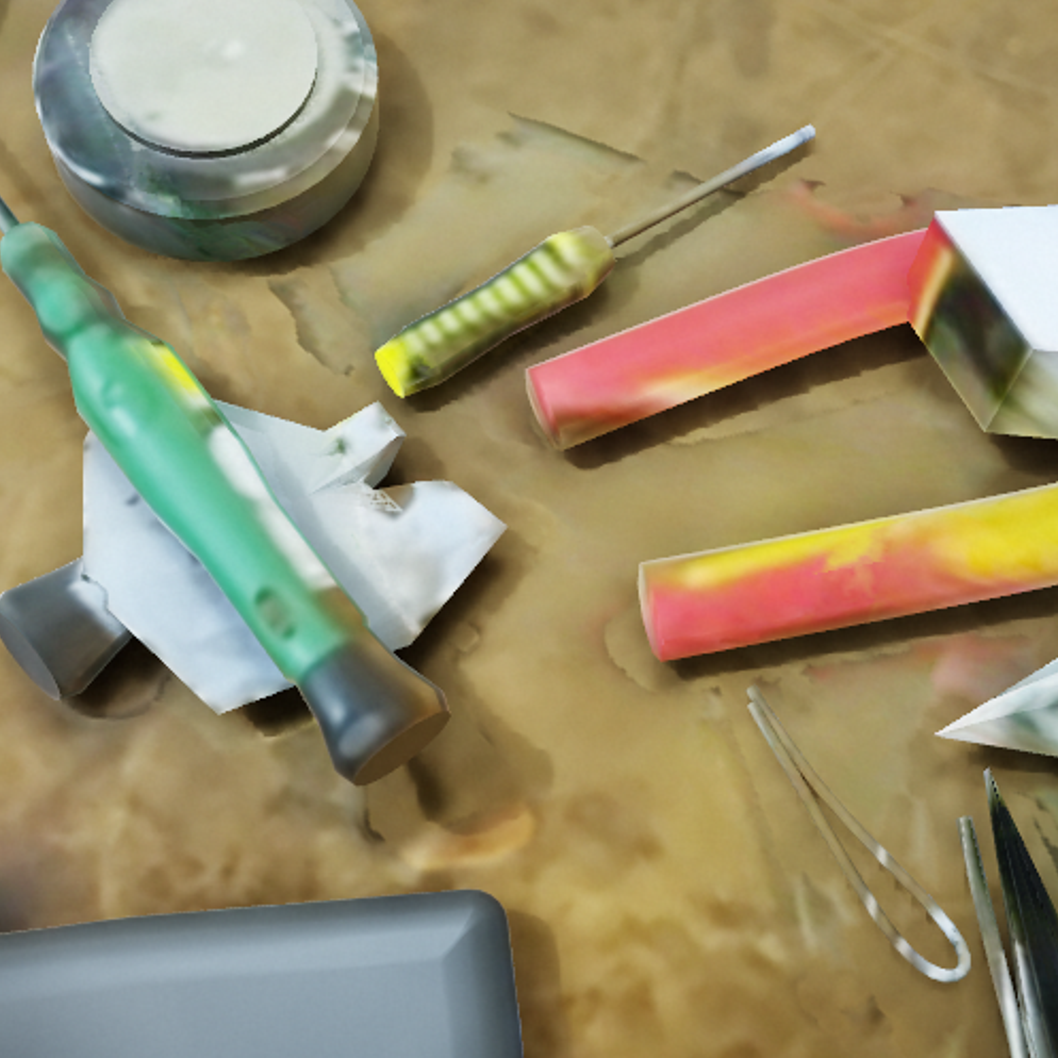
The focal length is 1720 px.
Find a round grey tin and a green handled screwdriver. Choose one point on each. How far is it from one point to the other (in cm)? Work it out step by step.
Round grey tin: pixel (256, 64), depth ~ 26.9 cm
Green handled screwdriver: pixel (375, 688), depth ~ 22.4 cm
Gap across the image ~ 9.7 cm
Depth gap = 26.9 - 22.4 = 4.5 cm
Distance = sqrt(gap across the image**2 + depth gap**2) = sqrt(9.7**2 + 4.5**2) = 10.7 cm
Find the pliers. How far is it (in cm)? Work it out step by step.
Location: (893, 560)
Edge pixels: (940, 507), (964, 604)
Apparent span = sqrt((964 - 940)**2 + (604 - 507)**2) = 100 px
Physical span ~ 1.5 cm
Distance from the camera = focal length * physical span / apparent span = 1720 * 1.5 / 100 = 25.8 cm
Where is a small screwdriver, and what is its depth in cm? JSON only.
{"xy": [471, 333], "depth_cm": 26.4}
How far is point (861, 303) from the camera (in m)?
0.264
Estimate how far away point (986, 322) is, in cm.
24.8
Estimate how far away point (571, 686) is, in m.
0.256
